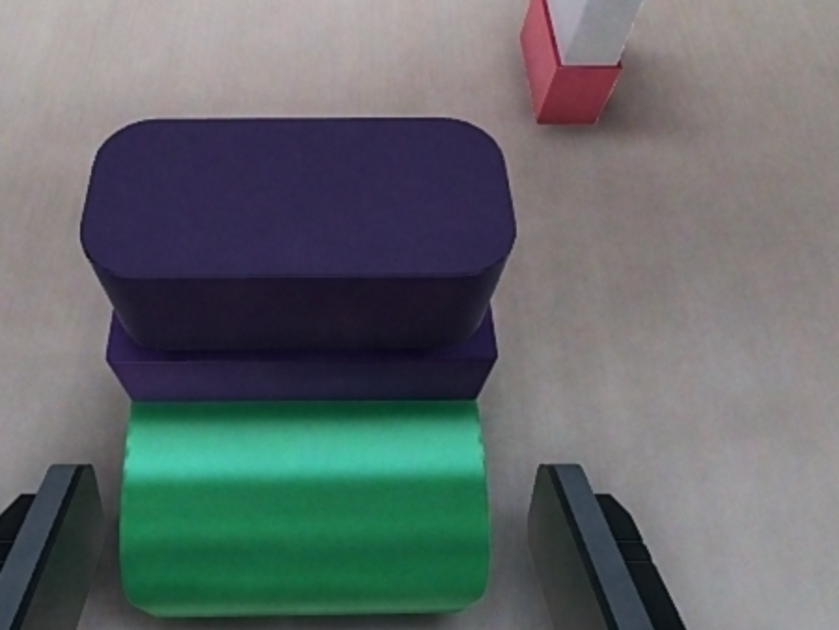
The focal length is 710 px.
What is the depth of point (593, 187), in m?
0.199
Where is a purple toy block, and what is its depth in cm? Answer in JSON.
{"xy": [366, 260], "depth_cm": 9.4}
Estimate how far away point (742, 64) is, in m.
0.224
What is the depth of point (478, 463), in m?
0.122
